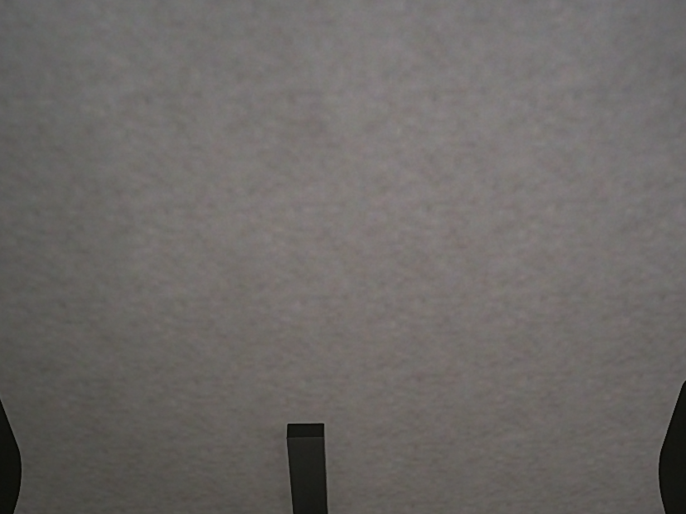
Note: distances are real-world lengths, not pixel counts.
Any idea how far point (14, 476) is from point (294, 512)? Answer: I'd say 1.959 m.
Depth reading at point (11, 504)? Answer: About 0.131 m from the camera.
Which is closer to the camera if you compare point (12, 472) and point (294, 512)? Answer: Point (12, 472) sits closer.
How far from the camera would you say point (301, 481) is? Answer: 1.956 m.
Out of point (323, 448) and point (685, 478), which one is the farther away? Answer: point (323, 448)
How far from the camera would you say point (14, 476) is? Answer: Depth: 0.132 m.
